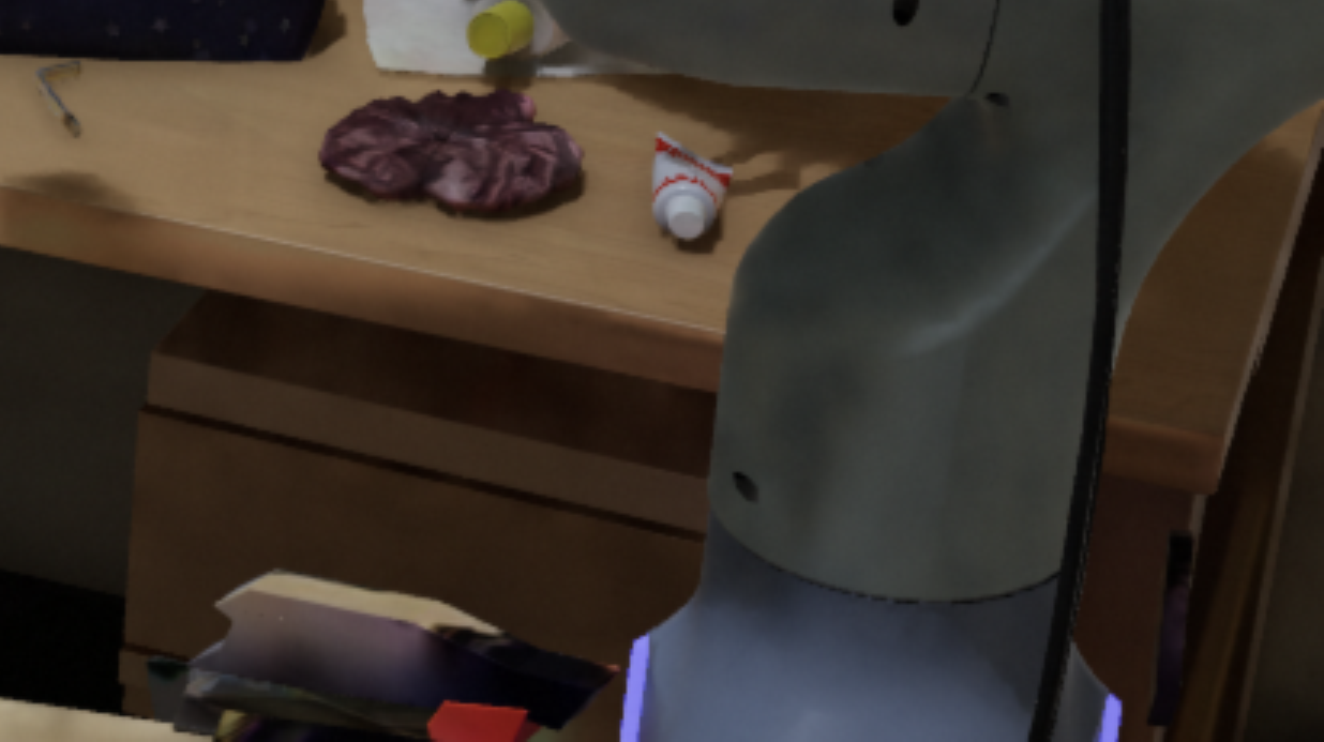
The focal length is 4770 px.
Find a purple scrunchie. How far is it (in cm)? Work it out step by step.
Position in the image: (441, 142)
Endpoints: (318, 150), (584, 150)
Size in the image = 584 - 318 = 266 px
Actual size ≈ 11.1 cm
Depth = focal length × actual size / size in the image = 4770 × 11.1 / 266 = 199.0 cm
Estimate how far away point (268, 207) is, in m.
1.927
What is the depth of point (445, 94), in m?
2.000
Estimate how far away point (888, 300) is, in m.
1.332
